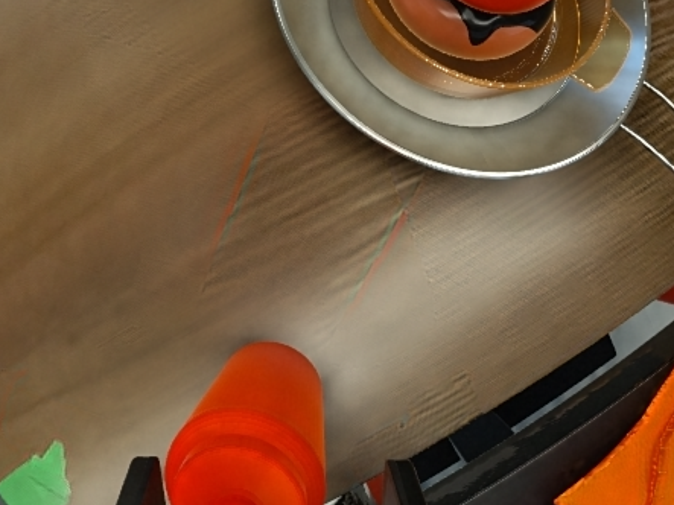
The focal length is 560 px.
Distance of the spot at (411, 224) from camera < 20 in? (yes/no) yes
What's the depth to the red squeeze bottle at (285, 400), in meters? ~0.130 m
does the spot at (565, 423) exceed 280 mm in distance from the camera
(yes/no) no
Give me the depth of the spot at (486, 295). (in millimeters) ~201 mm
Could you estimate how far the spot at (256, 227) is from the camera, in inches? ~7.6 in
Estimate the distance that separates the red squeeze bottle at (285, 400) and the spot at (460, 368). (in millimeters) ~93 mm
